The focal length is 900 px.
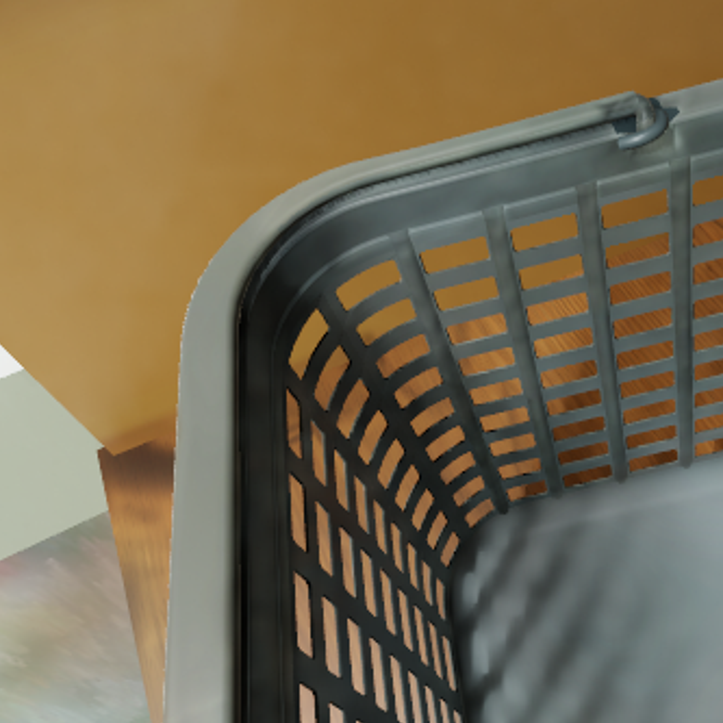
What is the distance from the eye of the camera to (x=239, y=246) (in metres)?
0.321

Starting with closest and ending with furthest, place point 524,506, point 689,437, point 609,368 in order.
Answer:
point 609,368 < point 689,437 < point 524,506

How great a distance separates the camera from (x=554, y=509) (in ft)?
1.631

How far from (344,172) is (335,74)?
0.148 m

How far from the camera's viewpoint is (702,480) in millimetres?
485

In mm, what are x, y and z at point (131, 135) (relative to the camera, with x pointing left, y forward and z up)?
(114, 453, 113)

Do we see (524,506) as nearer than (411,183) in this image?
No

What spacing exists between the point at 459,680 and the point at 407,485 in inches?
5.60

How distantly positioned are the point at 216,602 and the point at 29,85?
0.283m

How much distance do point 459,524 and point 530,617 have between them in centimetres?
6.1

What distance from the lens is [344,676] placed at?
302 millimetres

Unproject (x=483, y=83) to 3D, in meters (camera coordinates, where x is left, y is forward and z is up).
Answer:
(-0.067, 0.482, 0.153)

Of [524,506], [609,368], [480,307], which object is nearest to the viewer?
[480,307]

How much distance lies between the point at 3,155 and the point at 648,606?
0.393m

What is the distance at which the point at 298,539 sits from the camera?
0.569m

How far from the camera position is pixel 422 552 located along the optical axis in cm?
44.8

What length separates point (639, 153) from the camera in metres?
0.320

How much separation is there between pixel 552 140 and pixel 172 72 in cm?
20.4

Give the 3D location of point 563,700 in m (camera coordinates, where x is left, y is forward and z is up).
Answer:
(-0.100, 0.446, -0.167)

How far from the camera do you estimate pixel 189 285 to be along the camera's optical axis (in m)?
0.542

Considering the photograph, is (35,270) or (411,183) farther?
(35,270)

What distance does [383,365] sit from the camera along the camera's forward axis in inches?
24.69

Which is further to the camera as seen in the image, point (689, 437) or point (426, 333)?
point (689, 437)
